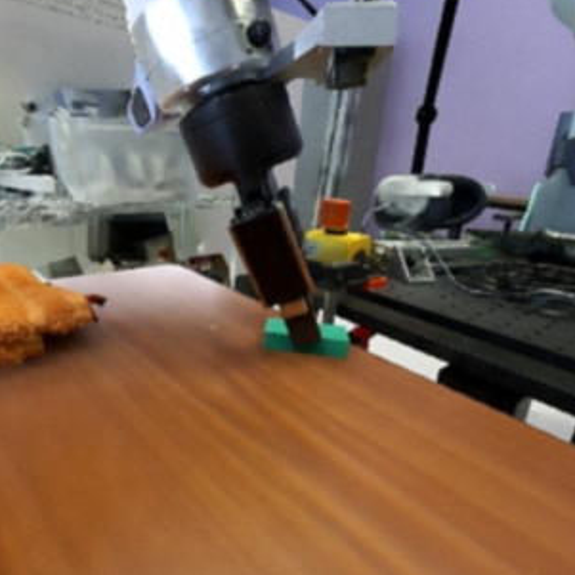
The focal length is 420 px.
> Could you estimate how far the headset at (465, 201) is from the camera? (in cm)
Approx. 76.4 cm.
> Could you estimate how far point (291, 348) is from the camera? (in cm)
Approx. 31.1 cm.
> Could you estimate how far point (289, 489) is from the camera? (in cm)
Approx. 18.3 cm.
> Could you estimate how far point (358, 69) is from the camera? (in cm)
Approx. 23.4 cm.
